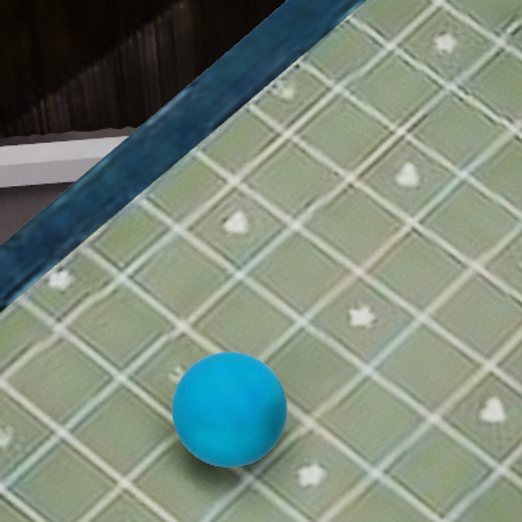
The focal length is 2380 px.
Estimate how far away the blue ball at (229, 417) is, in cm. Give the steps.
Real size ≈ 6.3 cm
Edge pixels: (229, 352), (229, 467)
Apparent size = 467 - 352 = 115 px
Depth = focal length * real size / apparent size = 2380 * 6.3 / 115 = 130.4 cm
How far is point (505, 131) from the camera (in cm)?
144.9
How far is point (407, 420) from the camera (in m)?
1.335
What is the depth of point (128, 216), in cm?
142.4
